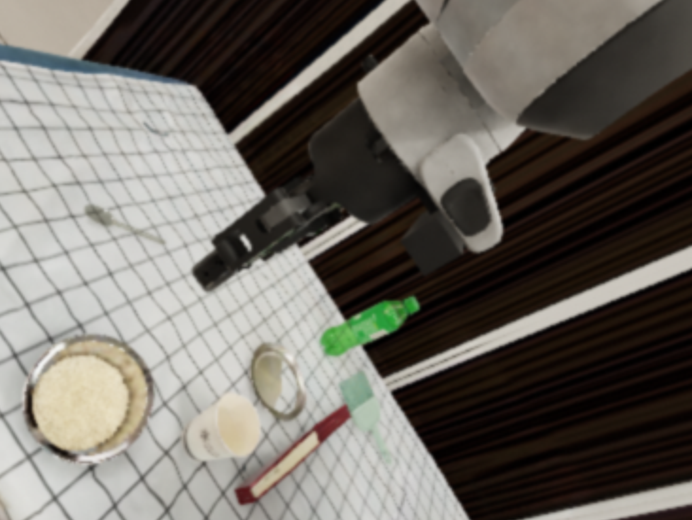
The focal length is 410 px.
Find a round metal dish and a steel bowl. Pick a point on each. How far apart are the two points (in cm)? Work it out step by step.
Round metal dish: at (267, 365), depth ≈ 72.2 cm
Steel bowl: at (59, 352), depth ≈ 43.1 cm
Offset in the image plane ≈ 20.1 cm
Depth offset = 72.2 − 43.1 = 29.1 cm
Straight-line distance = √(offset in the image plane² + depth offset²) = √(20.1² + 29.1²) = 35.4 cm
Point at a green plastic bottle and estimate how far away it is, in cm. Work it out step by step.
Position in the image: (373, 326)
Edges: (323, 348), (406, 306)
Size in the image = √((406 − 323)² + (348 − 306)²) = 93 px
True size ≈ 20.2 cm
Distance = focal length × true size / size in the image = 410 × 20.2 / 93 = 89.1 cm
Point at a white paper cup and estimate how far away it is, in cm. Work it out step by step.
Position in the image: (208, 441)
Edges: (204, 410), (240, 457)
Size in the image = √((240 − 204)² + (457 − 410)²) = 59 px
True size ≈ 7.3 cm
Distance = focal length × true size / size in the image = 410 × 7.3 / 59 = 50.7 cm
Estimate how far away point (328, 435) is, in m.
0.74
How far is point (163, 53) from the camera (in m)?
1.10
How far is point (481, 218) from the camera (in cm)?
23.0
